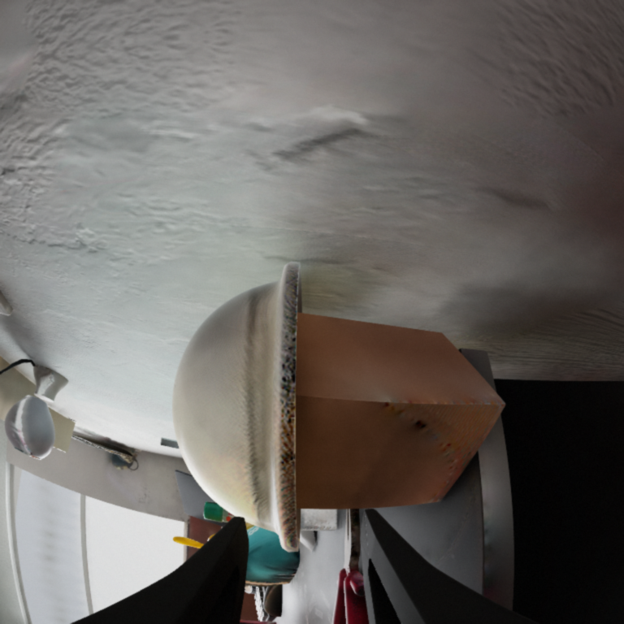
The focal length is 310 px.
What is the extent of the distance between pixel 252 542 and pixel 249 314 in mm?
523

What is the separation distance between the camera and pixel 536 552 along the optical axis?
0.10m

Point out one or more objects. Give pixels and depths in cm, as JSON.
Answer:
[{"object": "white rounded fixture", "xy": [22, 432], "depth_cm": 28.3}, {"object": "white round dome", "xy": [238, 461], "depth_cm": 9.1}]

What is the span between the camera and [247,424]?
91 millimetres

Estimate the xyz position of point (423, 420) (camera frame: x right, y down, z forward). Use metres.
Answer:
(0.040, 0.039, 0.103)

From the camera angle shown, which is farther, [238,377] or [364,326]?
[364,326]

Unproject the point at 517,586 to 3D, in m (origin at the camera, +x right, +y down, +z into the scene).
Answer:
(0.104, 0.139, 0.087)

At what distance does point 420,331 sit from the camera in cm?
16.1

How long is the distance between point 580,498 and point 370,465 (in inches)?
6.23

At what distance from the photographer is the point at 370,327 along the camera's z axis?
0.15m

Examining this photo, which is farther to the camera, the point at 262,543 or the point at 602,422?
the point at 262,543

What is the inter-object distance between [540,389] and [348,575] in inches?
7.87

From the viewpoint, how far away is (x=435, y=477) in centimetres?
12.0

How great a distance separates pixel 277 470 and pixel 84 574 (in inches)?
72.46

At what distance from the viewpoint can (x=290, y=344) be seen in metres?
0.09

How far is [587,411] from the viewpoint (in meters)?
0.16

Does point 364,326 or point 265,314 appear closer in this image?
point 265,314

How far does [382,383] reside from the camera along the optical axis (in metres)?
0.11
